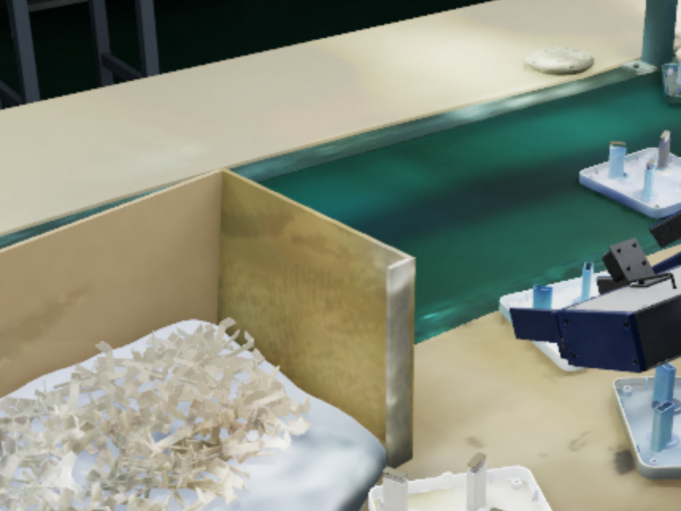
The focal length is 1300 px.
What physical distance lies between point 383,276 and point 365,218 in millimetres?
486

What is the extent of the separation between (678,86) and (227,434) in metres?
1.137

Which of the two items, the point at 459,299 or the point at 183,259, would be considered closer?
the point at 183,259

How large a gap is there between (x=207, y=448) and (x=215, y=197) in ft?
0.927

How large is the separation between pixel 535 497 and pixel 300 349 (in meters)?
0.273

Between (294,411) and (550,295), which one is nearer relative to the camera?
(294,411)

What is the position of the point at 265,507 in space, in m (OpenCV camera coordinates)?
(-0.060, 0.204, 1.059)

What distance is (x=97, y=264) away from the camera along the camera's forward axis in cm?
121.1

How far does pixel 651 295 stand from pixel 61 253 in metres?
0.532

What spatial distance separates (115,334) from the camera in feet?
4.128

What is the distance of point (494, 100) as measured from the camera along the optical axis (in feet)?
6.469

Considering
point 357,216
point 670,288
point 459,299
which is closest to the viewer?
point 670,288

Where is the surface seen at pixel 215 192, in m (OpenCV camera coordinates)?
(-0.123, -0.061, 1.272)

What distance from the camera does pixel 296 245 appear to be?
1.213 m

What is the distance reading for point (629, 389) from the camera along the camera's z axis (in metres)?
1.234

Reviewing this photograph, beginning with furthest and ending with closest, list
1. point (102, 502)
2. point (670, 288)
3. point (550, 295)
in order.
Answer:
point (550, 295) > point (102, 502) > point (670, 288)

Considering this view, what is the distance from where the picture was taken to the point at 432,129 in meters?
1.875

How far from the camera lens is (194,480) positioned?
1062 mm

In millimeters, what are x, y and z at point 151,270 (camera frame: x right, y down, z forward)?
(-182, 15, 1258)

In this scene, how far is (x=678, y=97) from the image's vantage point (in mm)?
1929

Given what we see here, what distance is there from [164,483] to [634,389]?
18.43 inches

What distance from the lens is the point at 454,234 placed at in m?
1.576

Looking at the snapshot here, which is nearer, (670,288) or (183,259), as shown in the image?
(670,288)
